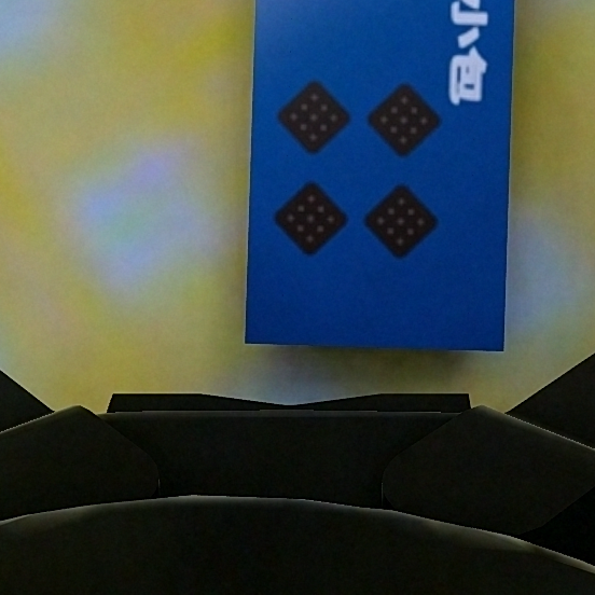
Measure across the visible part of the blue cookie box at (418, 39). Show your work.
True size: about 4.6 cm
Opposite edges: (254, 34), (513, 42)
Apparent size = sqrt((513 - 254)^2 + (42 - 34)^2) = 259 px
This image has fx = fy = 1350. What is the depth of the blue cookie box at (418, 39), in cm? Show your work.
Depth = focal length * true size / apparent size = 1350 * 4.6 / 259 = 24.0 cm
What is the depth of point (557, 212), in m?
0.287
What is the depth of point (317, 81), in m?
0.240
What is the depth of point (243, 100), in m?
0.287
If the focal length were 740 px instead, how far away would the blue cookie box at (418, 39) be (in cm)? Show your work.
Depth = focal length * true size / apparent size = 740 * 4.6 / 259 = 13.1 cm
